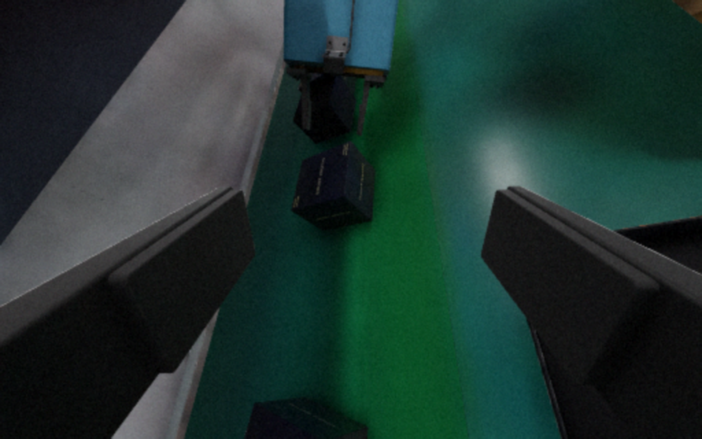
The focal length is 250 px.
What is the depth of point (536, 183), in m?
0.268
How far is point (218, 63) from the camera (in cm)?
65.3
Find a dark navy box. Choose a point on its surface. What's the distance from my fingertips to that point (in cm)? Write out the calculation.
Where the fingertips would meet: at (366, 224), depth ≈ 7.7 cm
Dark navy box: at (324, 202), depth ≈ 33.0 cm
Forward = object depth - fingertip depth = 33.0 - 7.7 = 25.3 cm
Right of the fingertips ≈ -3.9 cm
Down from the fingertips ≈ -2.4 cm
Straight-line distance = √(forward² + right² + down²) = √(25.3² + (-3.9)² + (-2.4)²) = 25.7 cm
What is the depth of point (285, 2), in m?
0.314
